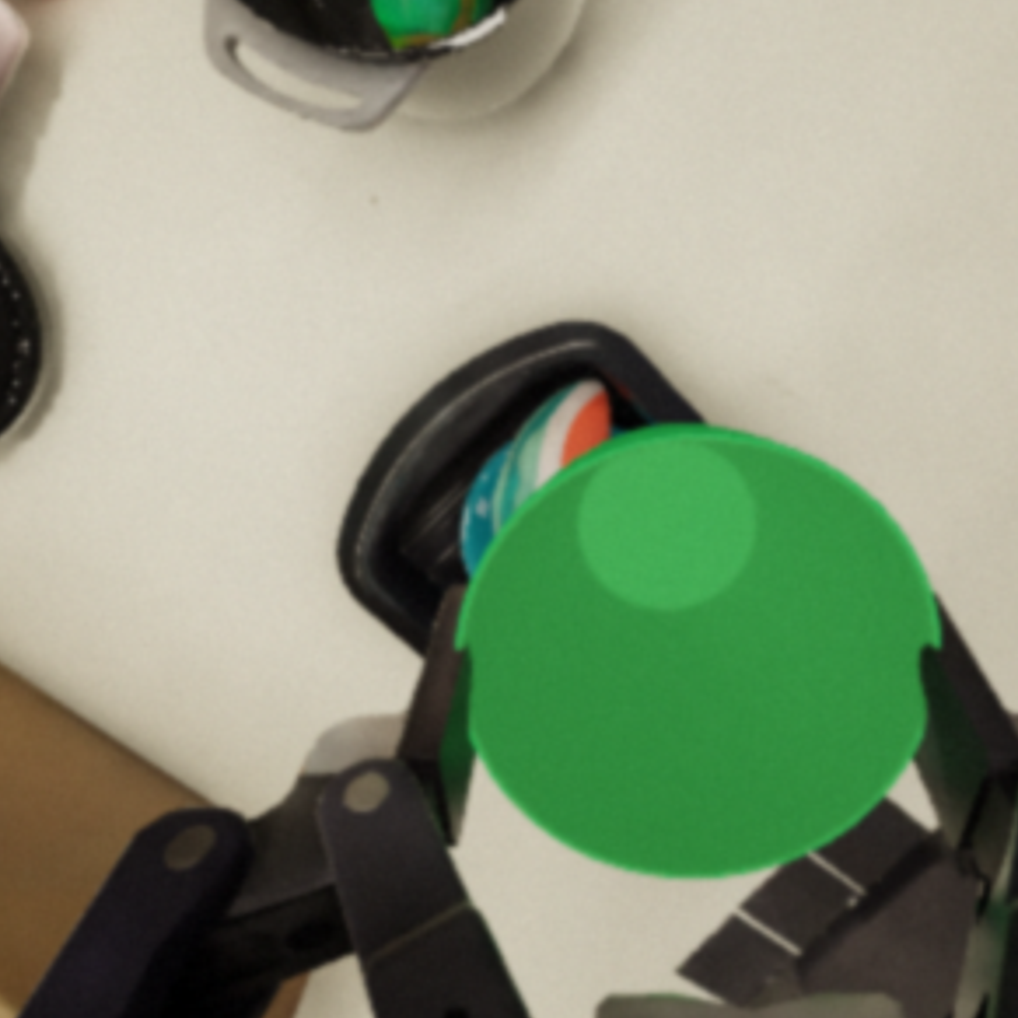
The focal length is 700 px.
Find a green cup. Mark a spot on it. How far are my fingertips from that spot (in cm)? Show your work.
Where the fingertips would meet: at (684, 602), depth ≈ 13.9 cm
Green cup: at (624, 613), depth ≈ 18.6 cm
Ahead = object depth - fingertip depth = 18.6 - 13.9 = 4.7 cm
Right of the fingertips ≈ -1.1 cm
Down from the fingertips ≈ 1.3 cm
Straight-line distance = √(ahead² + right² + down²) = √(4.7² + (-1.1)² + 1.3²) = 5.0 cm
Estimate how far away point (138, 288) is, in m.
0.278
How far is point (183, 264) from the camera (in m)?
0.277
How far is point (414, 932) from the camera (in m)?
0.070
